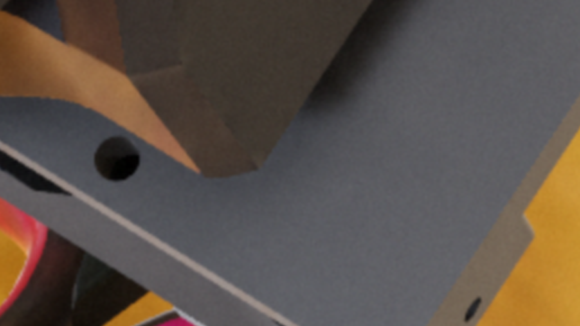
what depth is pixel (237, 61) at Around 0.428 m
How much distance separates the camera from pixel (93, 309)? Around 0.556 m
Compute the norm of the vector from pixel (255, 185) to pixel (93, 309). Around 0.092 m
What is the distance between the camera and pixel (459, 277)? Around 0.461 m
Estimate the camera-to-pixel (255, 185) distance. Around 0.466 m
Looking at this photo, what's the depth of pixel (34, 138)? Around 0.471 m
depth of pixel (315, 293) Around 0.462 m
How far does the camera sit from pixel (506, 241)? Around 0.467 m
